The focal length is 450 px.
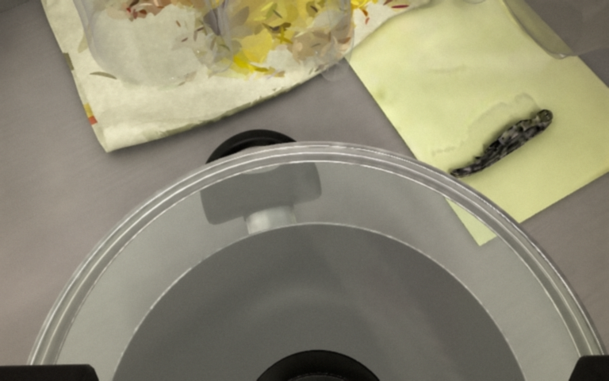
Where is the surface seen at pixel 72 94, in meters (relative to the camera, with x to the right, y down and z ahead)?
(-0.236, -0.098, 0.455)

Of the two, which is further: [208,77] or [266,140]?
[208,77]

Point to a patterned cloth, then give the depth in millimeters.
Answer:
[129, 115], 421 millimeters

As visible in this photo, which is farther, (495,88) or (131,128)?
(495,88)

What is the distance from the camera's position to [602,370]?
45mm

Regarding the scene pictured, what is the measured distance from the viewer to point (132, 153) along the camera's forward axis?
0.428 m

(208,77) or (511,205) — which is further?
(208,77)

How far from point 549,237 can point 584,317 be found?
0.224 m

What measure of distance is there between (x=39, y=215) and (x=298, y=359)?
1.117ft

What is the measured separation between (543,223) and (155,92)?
15.13 inches

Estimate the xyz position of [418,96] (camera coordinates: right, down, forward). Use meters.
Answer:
(0.113, -0.094, 0.445)

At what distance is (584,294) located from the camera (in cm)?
37.1

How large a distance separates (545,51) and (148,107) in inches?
16.03

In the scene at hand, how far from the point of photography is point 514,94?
444mm

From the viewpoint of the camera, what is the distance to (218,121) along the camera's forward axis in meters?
0.440

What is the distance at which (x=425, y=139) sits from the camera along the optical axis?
16.79 inches

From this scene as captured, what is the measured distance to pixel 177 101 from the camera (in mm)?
441

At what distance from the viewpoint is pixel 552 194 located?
403 mm
